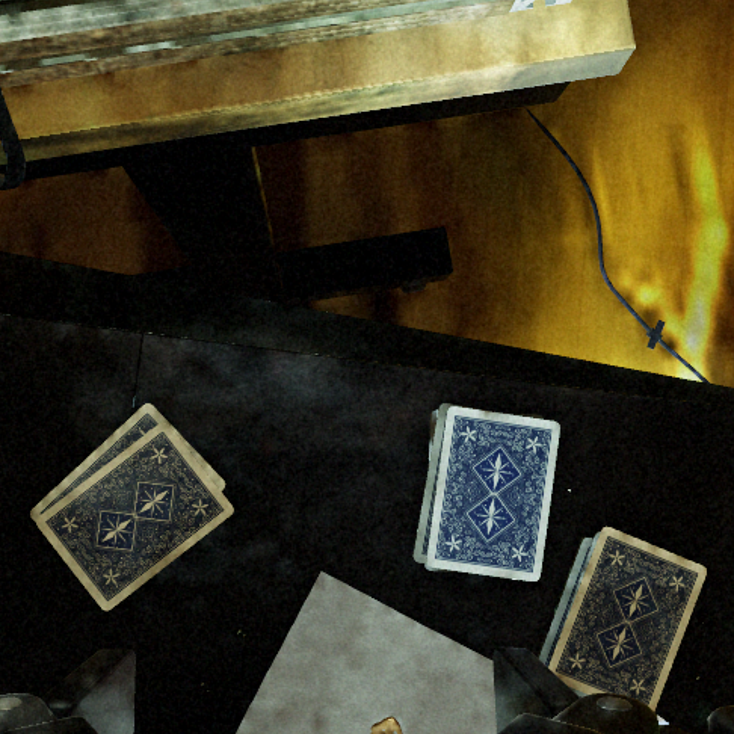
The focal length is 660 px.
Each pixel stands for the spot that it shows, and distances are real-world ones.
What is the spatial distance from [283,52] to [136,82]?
87 millimetres

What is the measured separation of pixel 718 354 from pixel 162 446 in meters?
1.09

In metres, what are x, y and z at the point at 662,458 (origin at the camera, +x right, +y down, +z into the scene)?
(0.167, 0.052, 0.379)

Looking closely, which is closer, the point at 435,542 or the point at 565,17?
the point at 435,542

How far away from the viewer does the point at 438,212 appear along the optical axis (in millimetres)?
1150

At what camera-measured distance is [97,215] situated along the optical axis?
110.0 centimetres

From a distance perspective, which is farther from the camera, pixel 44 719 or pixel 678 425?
pixel 678 425

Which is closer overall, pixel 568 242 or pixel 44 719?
pixel 44 719

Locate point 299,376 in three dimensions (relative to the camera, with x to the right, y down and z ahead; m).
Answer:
(-0.038, 0.006, 0.366)

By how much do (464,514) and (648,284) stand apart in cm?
94.3

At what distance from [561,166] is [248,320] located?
0.74 m

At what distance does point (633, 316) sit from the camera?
3.815ft

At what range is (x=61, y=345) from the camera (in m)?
0.36

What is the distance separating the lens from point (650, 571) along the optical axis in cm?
36.6

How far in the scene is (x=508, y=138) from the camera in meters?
1.17

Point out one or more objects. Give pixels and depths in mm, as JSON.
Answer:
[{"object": "cards", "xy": [114, 539], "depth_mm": 345}]

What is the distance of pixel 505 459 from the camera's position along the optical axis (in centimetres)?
36.5

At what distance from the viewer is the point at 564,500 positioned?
14.66 inches
